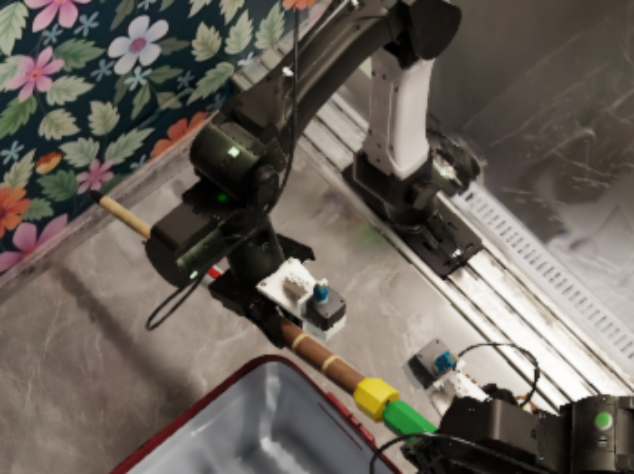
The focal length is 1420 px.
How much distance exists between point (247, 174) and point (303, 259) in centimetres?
16.6

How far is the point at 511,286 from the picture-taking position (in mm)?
1714

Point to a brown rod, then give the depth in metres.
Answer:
(321,360), 1.485 metres

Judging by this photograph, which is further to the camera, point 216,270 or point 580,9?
point 580,9

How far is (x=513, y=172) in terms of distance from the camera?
5.858ft

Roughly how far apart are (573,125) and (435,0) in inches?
18.47

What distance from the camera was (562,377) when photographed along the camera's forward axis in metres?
1.65

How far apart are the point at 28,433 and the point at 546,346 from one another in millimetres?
630

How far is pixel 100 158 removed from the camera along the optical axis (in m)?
1.85

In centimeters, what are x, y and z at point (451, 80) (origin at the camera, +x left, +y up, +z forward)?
(-17.5, 20.3, 186.1)

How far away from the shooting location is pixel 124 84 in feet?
5.84

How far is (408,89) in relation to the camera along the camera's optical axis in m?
1.52

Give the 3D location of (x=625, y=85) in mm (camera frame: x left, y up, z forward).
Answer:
(-390, 191, 1823)

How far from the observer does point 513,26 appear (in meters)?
1.89

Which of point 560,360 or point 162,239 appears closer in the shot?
point 162,239

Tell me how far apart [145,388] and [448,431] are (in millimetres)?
584

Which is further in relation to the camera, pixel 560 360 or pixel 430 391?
pixel 560 360

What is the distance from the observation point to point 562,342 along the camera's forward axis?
1673mm
